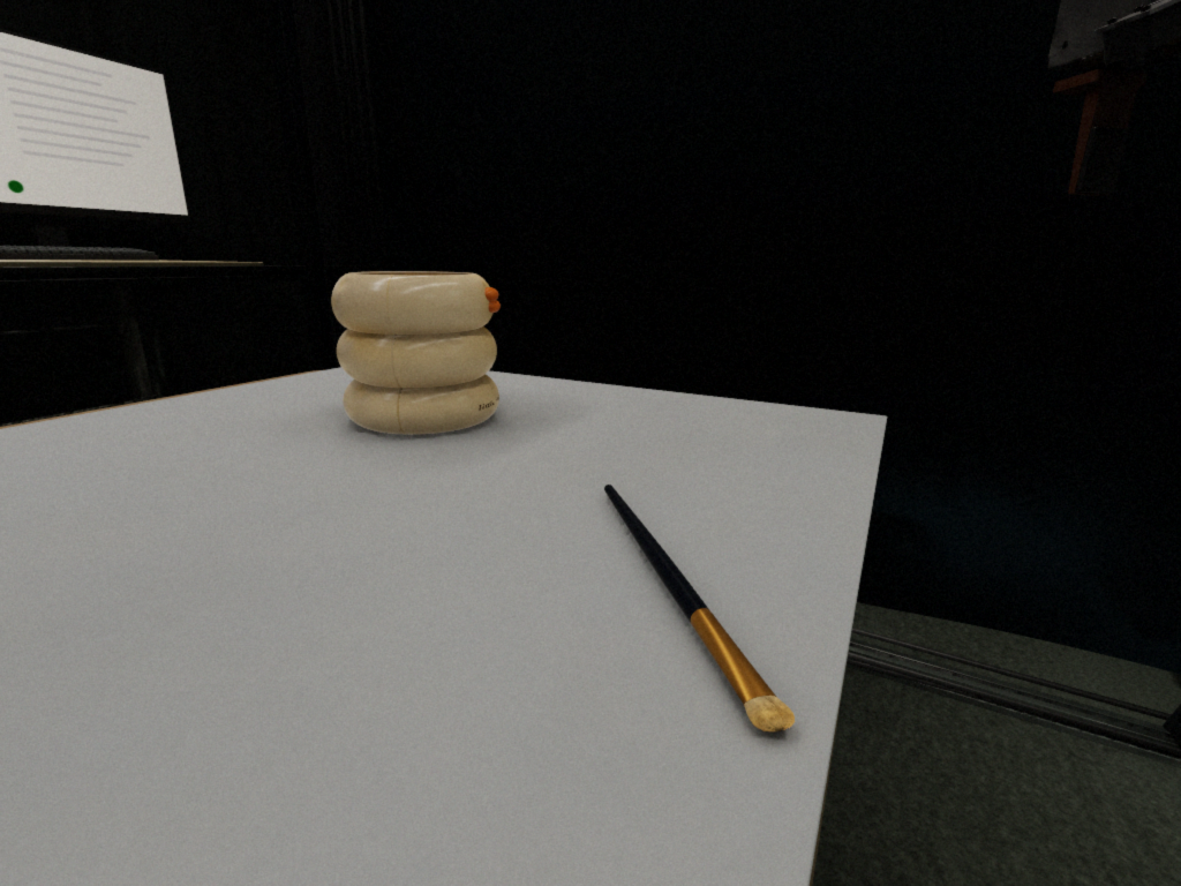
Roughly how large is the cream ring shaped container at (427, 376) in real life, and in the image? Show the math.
True size: about 9.7 cm
Edge pixels: (415, 271), (415, 433)
Size in the image = 433 - 271 = 162 px
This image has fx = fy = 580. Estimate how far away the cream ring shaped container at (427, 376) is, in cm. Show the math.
Distance = focal length * true size / size in the image = 580 * 9.7 / 162 = 34.7 cm
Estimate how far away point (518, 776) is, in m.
0.13
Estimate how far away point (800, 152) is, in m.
1.11
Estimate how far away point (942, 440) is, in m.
1.16
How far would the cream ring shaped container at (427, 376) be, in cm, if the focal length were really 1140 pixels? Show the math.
Distance = focal length * true size / size in the image = 1140 * 9.7 / 162 = 68.3 cm
